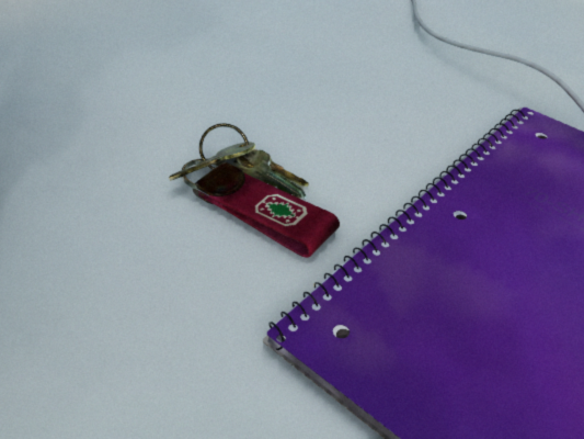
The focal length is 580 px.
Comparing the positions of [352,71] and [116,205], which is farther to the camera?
[352,71]

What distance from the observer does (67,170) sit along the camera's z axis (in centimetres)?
34.4

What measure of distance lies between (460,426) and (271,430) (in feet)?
0.24

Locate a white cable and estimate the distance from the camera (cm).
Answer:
[460,45], 45.0 cm

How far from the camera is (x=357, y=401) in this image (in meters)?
0.23

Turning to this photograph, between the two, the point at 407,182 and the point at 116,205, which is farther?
the point at 407,182

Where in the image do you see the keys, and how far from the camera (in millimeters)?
[300, 234], 298 millimeters

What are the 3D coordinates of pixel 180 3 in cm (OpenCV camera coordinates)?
(-10.0, -19.3, 52.0)

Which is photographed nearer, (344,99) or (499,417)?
(499,417)

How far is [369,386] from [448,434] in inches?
1.37

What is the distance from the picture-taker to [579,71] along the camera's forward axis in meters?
0.47

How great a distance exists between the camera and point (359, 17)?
520 mm

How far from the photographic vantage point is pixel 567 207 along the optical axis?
325mm

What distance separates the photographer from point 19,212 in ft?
1.04

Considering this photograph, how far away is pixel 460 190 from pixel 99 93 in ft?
0.83

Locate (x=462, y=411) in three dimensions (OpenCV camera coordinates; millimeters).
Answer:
(68, 76, 231)

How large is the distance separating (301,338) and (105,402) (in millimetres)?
85

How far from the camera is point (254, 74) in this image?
437mm

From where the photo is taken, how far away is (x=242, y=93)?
416 mm
